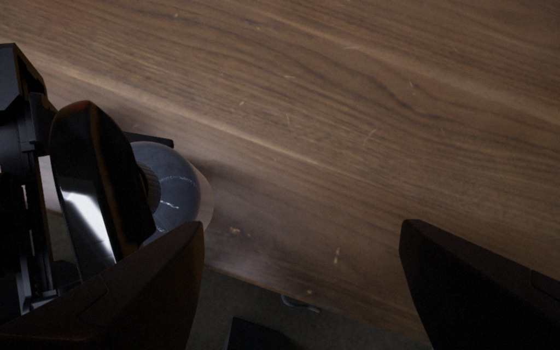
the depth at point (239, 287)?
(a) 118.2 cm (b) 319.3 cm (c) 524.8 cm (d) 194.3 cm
a
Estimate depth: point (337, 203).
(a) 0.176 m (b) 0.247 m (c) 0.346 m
c
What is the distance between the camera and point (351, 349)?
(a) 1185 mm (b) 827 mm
a
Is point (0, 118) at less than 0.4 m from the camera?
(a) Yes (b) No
a
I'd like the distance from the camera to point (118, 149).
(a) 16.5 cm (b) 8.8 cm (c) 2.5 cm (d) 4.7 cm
a
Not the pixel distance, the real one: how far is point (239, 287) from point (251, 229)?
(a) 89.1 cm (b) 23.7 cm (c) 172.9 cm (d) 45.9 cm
a
